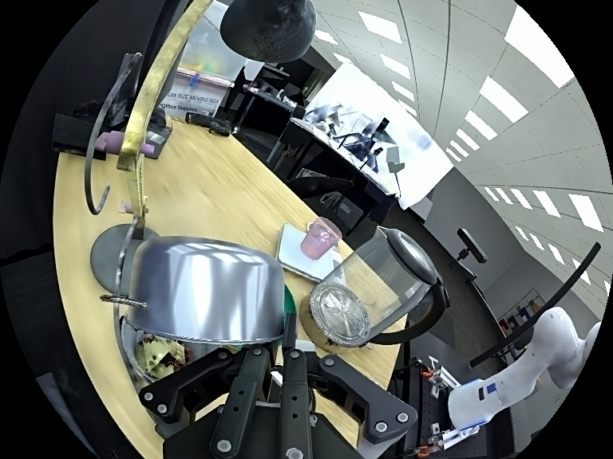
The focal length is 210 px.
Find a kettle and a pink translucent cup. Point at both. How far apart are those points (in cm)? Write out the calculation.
Kettle: at (404, 275), depth ≈ 27.4 cm
Pink translucent cup: at (315, 244), depth ≈ 48.0 cm
Difference in the image plane ≈ 12.1 cm
Depth difference = 48.0 - 27.4 = 20.6 cm
Straight-line distance = √(difference in the image plane² + depth difference²) = √(12.1² + 20.6²) = 23.9 cm
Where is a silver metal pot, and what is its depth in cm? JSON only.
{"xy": [234, 310], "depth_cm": 9.6}
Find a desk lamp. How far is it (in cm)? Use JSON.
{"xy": [116, 142], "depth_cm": 10.1}
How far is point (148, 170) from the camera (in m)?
0.429
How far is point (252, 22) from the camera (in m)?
0.174
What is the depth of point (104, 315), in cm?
18.2
